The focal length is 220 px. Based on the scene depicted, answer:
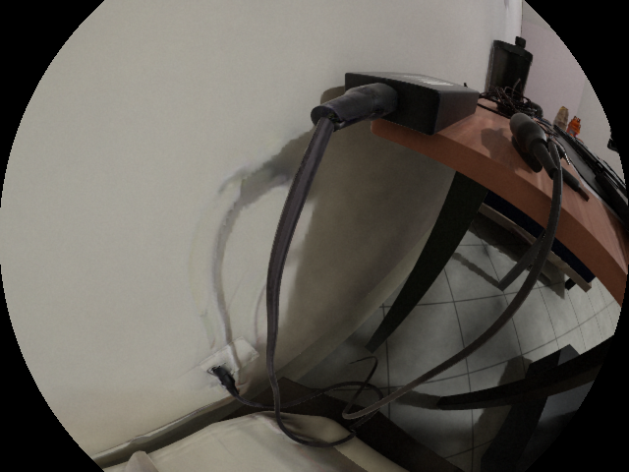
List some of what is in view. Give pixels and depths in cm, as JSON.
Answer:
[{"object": "dark grey cable", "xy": [528, 287], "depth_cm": 5.5}, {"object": "white wall socket", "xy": [231, 354], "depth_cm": 23.1}, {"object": "black power brick", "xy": [442, 106], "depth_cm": 8.9}]

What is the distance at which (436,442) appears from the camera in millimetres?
446

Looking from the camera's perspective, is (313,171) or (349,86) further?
(349,86)

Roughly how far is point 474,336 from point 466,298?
0.198 meters

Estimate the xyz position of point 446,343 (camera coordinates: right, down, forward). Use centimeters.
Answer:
(55.4, 45.1, 71.7)

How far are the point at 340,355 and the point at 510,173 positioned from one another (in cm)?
82.4

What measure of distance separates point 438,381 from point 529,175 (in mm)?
885

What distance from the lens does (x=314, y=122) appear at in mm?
81

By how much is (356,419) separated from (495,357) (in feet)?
2.723

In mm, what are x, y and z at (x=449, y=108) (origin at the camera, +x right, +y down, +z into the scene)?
(82, -77, 98)

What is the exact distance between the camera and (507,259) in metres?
0.957

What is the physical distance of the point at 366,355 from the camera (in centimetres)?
73.4

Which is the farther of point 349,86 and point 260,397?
point 260,397

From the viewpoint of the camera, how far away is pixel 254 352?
0.887ft

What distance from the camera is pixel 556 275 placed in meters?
0.803

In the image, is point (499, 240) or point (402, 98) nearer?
point (402, 98)

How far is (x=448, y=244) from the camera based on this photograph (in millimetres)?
259

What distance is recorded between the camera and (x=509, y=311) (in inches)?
2.41
